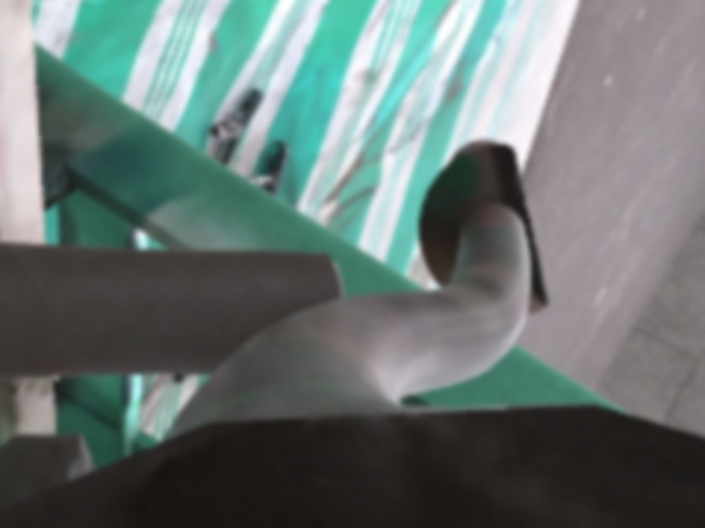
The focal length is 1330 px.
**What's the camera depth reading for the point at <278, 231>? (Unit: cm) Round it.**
55cm

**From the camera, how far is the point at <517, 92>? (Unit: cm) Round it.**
162cm

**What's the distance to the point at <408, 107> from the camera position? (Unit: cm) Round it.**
132cm

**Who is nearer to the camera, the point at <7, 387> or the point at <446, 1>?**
the point at <7, 387>

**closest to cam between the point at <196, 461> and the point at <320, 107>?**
the point at <196, 461>

